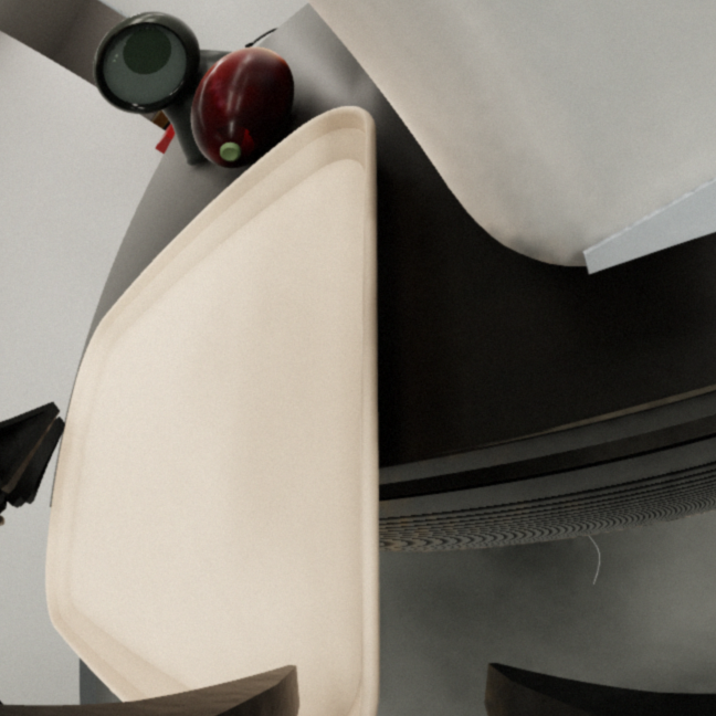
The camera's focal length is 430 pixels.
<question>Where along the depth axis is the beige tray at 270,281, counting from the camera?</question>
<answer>17.2 centimeters.</answer>
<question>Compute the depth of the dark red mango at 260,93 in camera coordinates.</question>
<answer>20.6 centimeters.</answer>
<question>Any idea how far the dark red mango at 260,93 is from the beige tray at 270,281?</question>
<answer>12.3 centimeters.</answer>
